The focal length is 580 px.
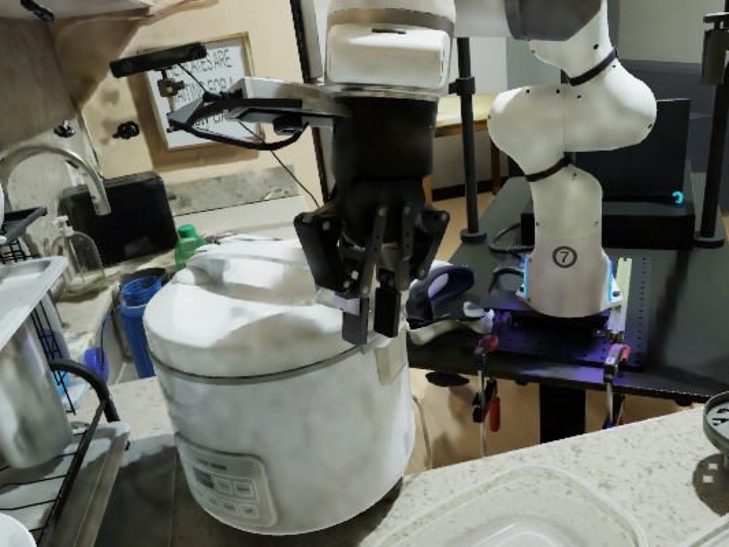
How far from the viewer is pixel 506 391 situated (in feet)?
7.248

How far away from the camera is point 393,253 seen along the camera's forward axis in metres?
0.438

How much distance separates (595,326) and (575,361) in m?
0.113

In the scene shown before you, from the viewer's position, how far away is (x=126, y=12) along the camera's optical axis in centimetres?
158.2

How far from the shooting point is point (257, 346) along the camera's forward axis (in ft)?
1.588

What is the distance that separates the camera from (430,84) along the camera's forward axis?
33.9 cm

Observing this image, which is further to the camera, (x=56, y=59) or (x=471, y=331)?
(x=56, y=59)

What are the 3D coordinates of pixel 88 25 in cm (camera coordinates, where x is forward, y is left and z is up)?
(157.5, 75.1, 67.4)

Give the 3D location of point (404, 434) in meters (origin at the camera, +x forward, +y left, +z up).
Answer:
(0.606, -0.041, -0.167)

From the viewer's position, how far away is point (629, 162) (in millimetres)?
1387

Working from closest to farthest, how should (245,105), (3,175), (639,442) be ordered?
(245,105) → (639,442) → (3,175)

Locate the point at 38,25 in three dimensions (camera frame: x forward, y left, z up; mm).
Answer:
(1489, 837, 638)

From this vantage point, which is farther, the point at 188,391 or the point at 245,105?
the point at 188,391

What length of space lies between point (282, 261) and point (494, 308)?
24.51 inches

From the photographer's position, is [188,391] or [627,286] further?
[627,286]

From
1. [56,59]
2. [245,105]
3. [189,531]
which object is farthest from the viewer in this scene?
[56,59]

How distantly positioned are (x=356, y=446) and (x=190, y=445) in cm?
15.6

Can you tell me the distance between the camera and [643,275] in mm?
1206

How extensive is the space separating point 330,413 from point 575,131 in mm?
633

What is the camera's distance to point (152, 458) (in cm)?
73.4

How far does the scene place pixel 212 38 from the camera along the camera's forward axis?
5.302 ft

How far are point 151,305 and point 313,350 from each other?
0.192m

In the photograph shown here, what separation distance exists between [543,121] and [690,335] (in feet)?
1.467
